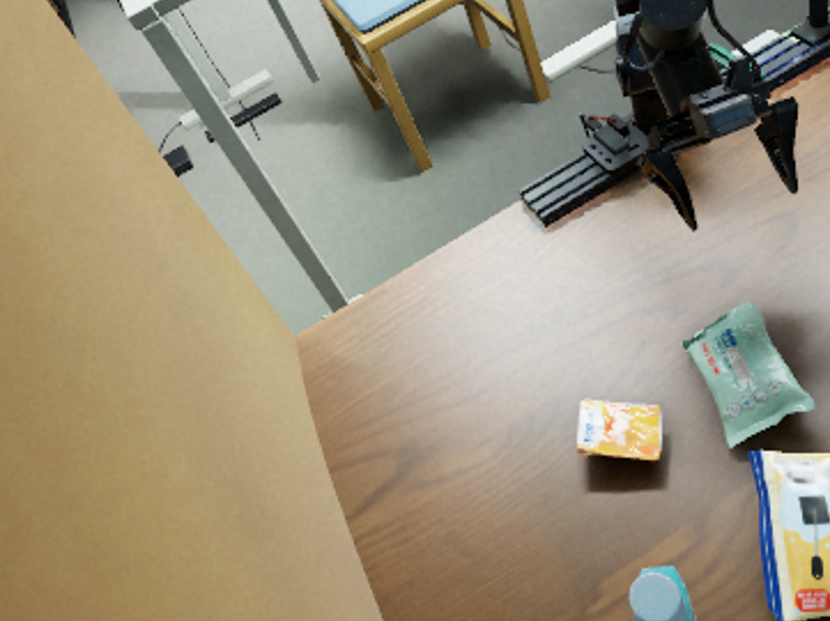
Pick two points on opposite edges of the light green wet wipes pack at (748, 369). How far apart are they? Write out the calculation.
True size ~ 7.1 cm
Edges: (708, 388), (779, 356)
Apparent size = sqrt((779 - 708)**2 + (388 - 356)**2) = 78 px
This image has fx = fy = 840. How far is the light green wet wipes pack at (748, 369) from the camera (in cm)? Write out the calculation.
Distance from the camera = focal length * true size / apparent size = 840 * 7.1 / 78 = 76.5 cm
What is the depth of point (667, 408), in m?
0.81
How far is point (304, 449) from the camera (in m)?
0.82
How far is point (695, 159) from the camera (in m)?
1.02
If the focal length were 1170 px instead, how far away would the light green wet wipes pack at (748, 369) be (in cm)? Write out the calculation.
Distance from the camera = focal length * true size / apparent size = 1170 * 7.1 / 78 = 106.5 cm
